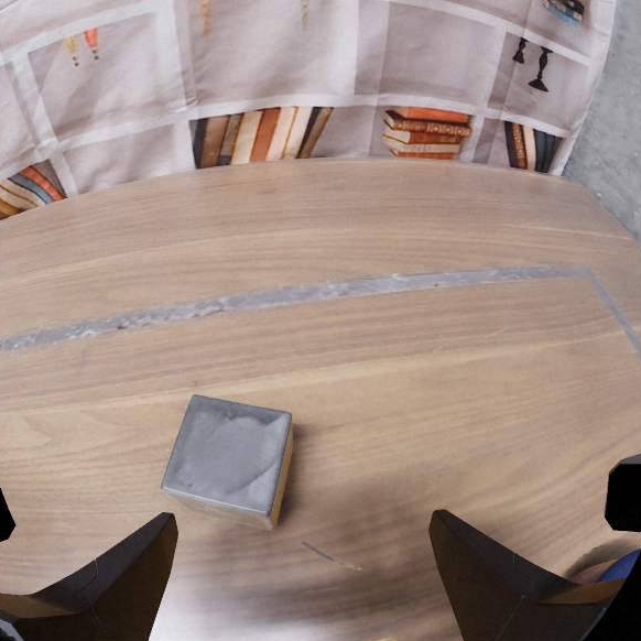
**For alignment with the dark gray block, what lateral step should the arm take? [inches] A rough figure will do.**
Left 1 in.

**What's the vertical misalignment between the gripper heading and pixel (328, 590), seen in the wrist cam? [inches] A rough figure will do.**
Down 3 in.

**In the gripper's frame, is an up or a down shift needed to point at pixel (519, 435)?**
Down.

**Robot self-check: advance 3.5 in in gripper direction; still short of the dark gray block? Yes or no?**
No.

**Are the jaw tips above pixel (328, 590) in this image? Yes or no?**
Yes.

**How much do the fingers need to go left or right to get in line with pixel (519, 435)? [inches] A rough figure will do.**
Right 6 in.

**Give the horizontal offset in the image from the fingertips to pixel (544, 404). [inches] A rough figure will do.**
Right 8 in.

